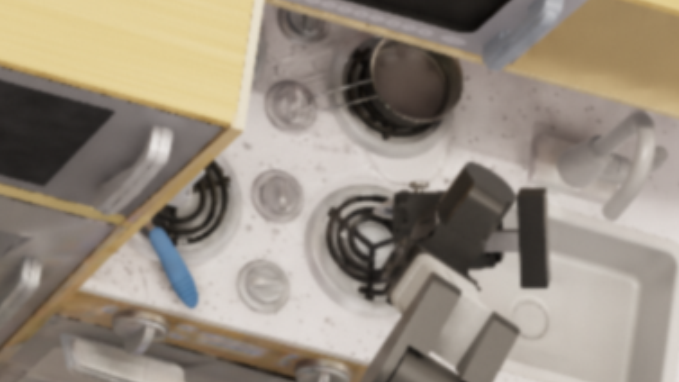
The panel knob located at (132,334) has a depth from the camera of 4.52 metres.
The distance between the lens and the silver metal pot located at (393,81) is 4.62 metres.
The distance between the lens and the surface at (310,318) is 4.52 metres.
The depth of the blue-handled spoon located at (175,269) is 4.46 metres.
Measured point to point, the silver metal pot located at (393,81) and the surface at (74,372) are 0.42 metres apart.
